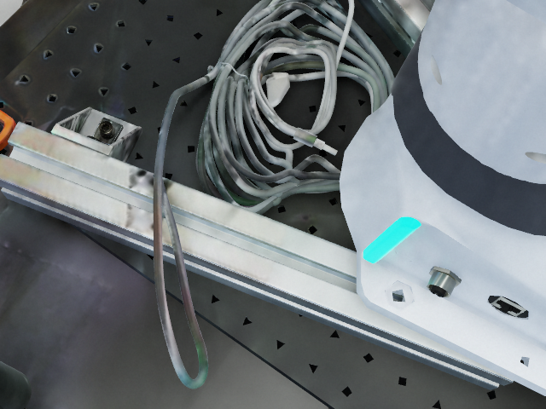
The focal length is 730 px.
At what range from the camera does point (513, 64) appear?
25.1cm

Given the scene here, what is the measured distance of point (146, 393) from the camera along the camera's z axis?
0.453m

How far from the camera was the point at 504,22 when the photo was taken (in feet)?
0.804

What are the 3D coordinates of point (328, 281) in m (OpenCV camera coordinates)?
(0.034, 0.047, 0.444)

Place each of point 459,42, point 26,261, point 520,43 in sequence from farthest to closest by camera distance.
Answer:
point 26,261 > point 459,42 > point 520,43

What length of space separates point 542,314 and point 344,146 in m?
0.186

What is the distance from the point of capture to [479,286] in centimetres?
38.7

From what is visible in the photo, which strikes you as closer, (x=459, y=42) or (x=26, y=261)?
(x=459, y=42)

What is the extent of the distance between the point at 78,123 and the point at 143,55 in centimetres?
7.6

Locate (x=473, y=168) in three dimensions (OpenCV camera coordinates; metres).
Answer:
(0.087, -0.016, 0.314)

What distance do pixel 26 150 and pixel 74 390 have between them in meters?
0.152

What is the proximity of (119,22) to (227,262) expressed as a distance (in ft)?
0.704

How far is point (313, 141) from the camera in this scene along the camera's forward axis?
0.477 m

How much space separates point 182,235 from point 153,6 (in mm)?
198

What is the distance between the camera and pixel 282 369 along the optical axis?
0.452m

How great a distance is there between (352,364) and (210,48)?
245 millimetres

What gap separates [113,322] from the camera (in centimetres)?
46.7

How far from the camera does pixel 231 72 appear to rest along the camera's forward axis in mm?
518

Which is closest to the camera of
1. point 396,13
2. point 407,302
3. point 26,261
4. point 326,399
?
point 407,302

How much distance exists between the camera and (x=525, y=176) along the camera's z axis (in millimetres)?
304

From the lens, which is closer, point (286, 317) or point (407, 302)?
point (407, 302)

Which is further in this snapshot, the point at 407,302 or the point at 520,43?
the point at 407,302

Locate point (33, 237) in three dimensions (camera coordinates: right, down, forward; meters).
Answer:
(-0.159, 0.022, 0.484)
